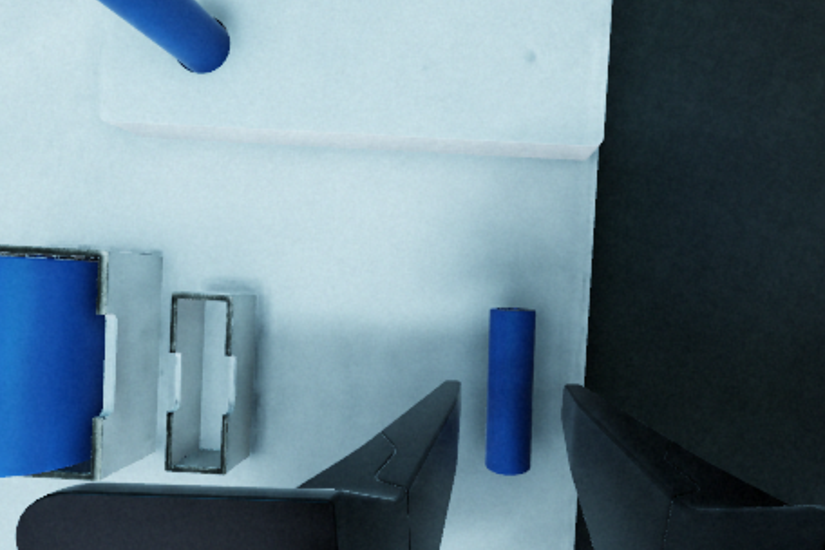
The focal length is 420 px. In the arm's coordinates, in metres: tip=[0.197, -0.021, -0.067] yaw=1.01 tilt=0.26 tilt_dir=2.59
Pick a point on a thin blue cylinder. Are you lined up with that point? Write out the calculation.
Thin blue cylinder: at (516, 344)
Spot straight below the gripper: (508, 389)
Gap right in the image ≈ 0.001 m
Gap up in the image ≈ 0.013 m
Image right, in the arm's axes = (cos(yaw), sin(yaw)) = (cos(1.01), sin(1.01)) = (0.532, 0.847)
Image up, in the arm's axes = (-sin(yaw), cos(yaw)) = (-0.847, 0.532)
Move = gap right × image right + gap up × image up = 0.001 × (0.532, 0.847) + 0.013 × (-0.847, 0.532) = (-0.010, 0.008) m
Goal = tip + move = (0.197, -0.021) + (-0.010, 0.008) = (0.187, -0.013) m
Length of the move = √((-0.010)² + 0.008²) = 0.013 m
Lined up (within 0.02 m)? 0.013 < 0.02, so yes
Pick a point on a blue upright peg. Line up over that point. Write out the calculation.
Blue upright peg: at (163, 20)
Spot straight below the gripper: (508, 389)
Gap right in the image ≈ -0.089 m
Gap up in the image ≈ 0.092 m
Image right, in the arm's axes = (cos(yaw), sin(yaw)) = (cos(1.01), sin(1.01)) = (0.532, 0.847)
Image up, in the arm's axes = (-sin(yaw), cos(yaw)) = (-0.847, 0.532)
Move = gap right × image right + gap up × image up = -0.089 × (0.532, 0.847) + 0.092 × (-0.847, 0.532) = (-0.125, -0.026) m
Goal = tip + move = (0.197, -0.021) + (-0.125, -0.026) = (0.072, -0.047) m
Length of the move = √((-0.125)² + (-0.026)²) = 0.128 m
Lined up already (within 0.02 m)? 0.128 ≥ 0.02, so no
